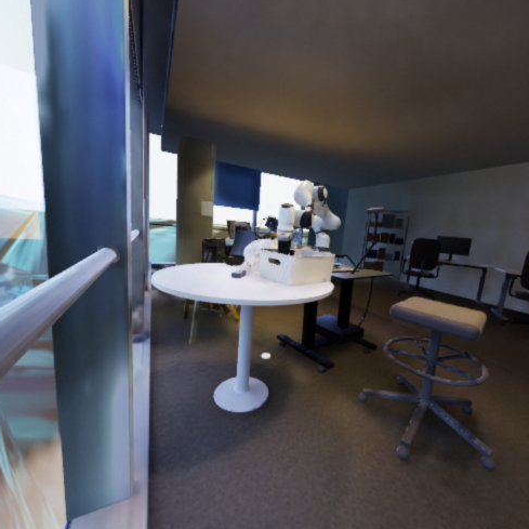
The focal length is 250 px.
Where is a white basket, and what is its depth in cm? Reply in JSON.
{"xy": [303, 267], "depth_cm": 130.6}
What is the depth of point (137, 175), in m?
1.980
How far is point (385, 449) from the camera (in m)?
1.236
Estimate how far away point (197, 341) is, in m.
2.194
